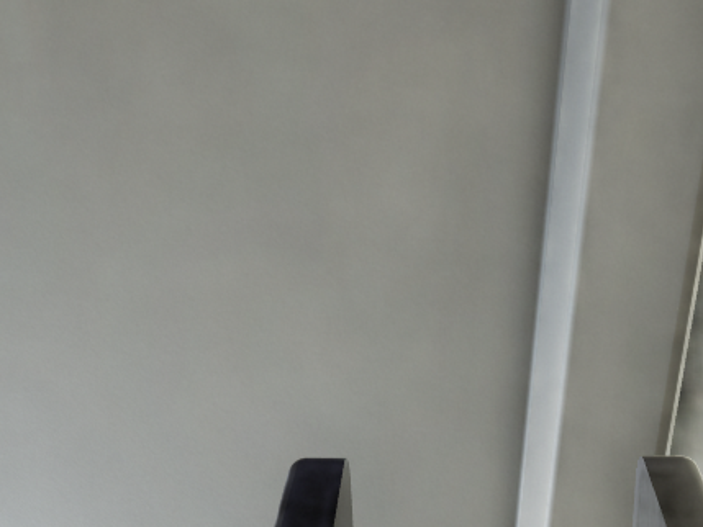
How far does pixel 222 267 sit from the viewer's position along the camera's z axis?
192 millimetres

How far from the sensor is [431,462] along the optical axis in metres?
0.191

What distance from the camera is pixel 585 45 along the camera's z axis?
5.70 inches

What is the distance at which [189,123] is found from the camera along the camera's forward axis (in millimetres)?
183

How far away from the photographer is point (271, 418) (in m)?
0.201

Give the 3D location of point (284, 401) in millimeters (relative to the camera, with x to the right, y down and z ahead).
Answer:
(-12, 24, 198)

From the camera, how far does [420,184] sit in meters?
0.171

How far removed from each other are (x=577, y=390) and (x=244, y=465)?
7.4 cm

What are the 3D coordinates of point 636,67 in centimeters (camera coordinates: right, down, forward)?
(3.6, -2.4, 13.9)

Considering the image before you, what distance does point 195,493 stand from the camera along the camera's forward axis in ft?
0.711

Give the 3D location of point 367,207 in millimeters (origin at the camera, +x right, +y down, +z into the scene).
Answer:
(3, -9, 176)

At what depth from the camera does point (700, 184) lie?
14.1 centimetres

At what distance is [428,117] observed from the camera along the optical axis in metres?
0.166
